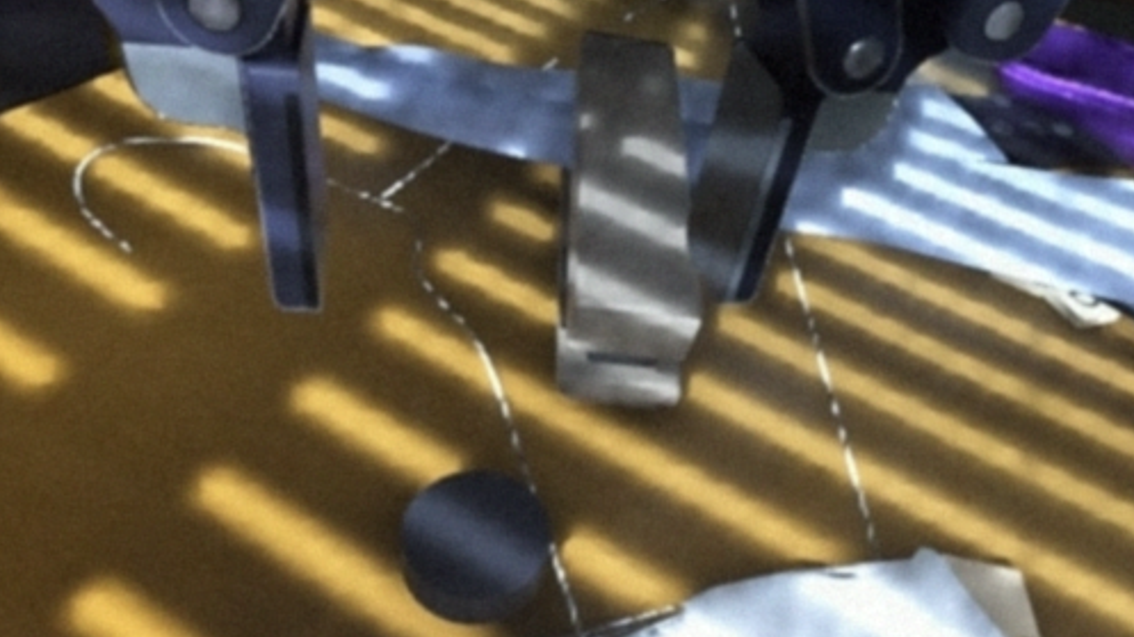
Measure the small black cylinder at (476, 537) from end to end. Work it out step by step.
Real span: about 3.2 cm
Edge pixels: (471, 625), (480, 470)
Apparent span = sqrt((480 - 471)^2 + (625 - 470)^2) = 155 px
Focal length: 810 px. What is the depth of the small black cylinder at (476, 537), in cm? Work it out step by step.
Depth = focal length * real span / apparent span = 810 * 3.2 / 155 = 16.7 cm
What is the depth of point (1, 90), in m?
1.341
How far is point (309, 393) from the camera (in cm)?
20.0
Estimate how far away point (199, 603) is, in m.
0.158
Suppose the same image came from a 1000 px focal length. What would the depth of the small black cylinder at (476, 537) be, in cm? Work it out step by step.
Depth = focal length * real span / apparent span = 1000 * 3.2 / 155 = 20.6 cm
